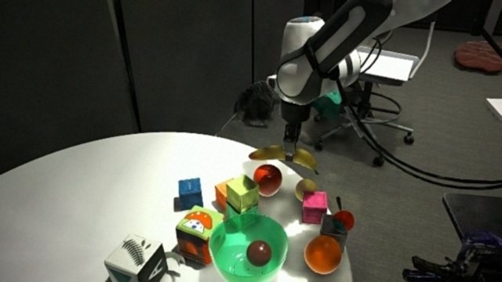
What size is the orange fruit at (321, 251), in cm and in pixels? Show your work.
Physical size ≈ 7.0 cm
Endpoints: (314, 237), (331, 271)
Size in the image = √((331 − 314)² + (271 − 237)²) = 38 px
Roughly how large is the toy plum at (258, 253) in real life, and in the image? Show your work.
Physical size ≈ 5.1 cm
Endpoints: (249, 263), (268, 244)
Size in the image = √((268 − 249)² + (263 − 244)²) = 27 px
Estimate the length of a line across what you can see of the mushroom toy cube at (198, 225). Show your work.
Physical size ≈ 10.6 cm
Endpoints: (189, 258), (204, 208)
Size in the image = √((204 − 189)² + (258 − 208)²) = 52 px
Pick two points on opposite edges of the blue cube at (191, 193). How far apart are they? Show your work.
Physical size ≈ 5.2 cm
Endpoints: (179, 195), (201, 192)
Size in the image = √((201 − 179)² + (195 − 192)²) = 22 px
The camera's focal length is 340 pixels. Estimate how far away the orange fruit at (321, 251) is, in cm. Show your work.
Distance from the camera = focal length × physical size / size in the image = 340 × 7.0 / 38 = 62.6 cm
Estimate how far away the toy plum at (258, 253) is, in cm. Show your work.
Distance from the camera = focal length × physical size / size in the image = 340 × 5.1 / 27 = 64.2 cm
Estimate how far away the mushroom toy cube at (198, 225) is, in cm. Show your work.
Distance from the camera = focal length × physical size / size in the image = 340 × 10.6 / 52 = 69.3 cm
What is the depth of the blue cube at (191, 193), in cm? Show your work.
Distance from the camera = focal length × physical size / size in the image = 340 × 5.2 / 22 = 80.4 cm
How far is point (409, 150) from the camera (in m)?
2.352
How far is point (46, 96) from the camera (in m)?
1.188
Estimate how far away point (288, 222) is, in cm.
79.4
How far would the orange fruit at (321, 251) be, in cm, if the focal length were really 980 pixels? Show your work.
Distance from the camera = focal length × physical size / size in the image = 980 × 7.0 / 38 = 180.5 cm
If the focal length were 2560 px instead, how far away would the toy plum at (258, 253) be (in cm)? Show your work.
Distance from the camera = focal length × physical size / size in the image = 2560 × 5.1 / 27 = 483.6 cm
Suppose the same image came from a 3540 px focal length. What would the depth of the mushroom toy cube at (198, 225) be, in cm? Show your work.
Distance from the camera = focal length × physical size / size in the image = 3540 × 10.6 / 52 = 721.6 cm
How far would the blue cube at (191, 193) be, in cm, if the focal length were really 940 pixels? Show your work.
Distance from the camera = focal length × physical size / size in the image = 940 × 5.2 / 22 = 222.2 cm
